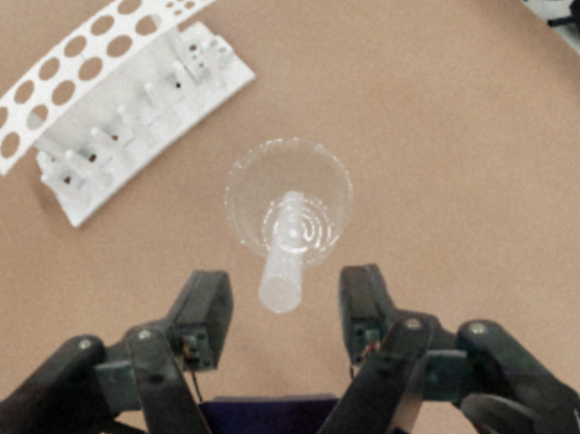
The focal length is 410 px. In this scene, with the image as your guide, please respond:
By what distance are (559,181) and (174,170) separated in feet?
1.21

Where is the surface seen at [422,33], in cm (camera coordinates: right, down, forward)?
(13.6, -19.3, 38.1)

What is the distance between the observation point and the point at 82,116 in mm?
338

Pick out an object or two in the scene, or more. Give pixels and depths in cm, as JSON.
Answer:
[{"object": "white test tube rack", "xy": [147, 116], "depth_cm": 37.1}, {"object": "translucent test tube", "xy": [281, 283], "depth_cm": 19.8}]

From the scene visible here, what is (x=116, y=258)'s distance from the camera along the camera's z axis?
346 millimetres

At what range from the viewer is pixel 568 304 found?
0.31m

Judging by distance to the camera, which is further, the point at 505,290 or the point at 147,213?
the point at 147,213

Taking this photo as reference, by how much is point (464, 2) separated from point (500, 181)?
0.22m

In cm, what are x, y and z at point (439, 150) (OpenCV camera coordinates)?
(13.5, -6.0, 34.9)

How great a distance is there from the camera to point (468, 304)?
1.037 ft

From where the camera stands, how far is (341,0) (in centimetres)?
39.7

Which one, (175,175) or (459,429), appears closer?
(459,429)

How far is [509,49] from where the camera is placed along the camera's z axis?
371 millimetres

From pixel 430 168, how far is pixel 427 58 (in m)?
0.12

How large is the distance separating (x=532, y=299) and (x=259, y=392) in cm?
25.0

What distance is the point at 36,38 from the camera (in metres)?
0.42

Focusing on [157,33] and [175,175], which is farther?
[175,175]

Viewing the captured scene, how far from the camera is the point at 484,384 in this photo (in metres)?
0.09
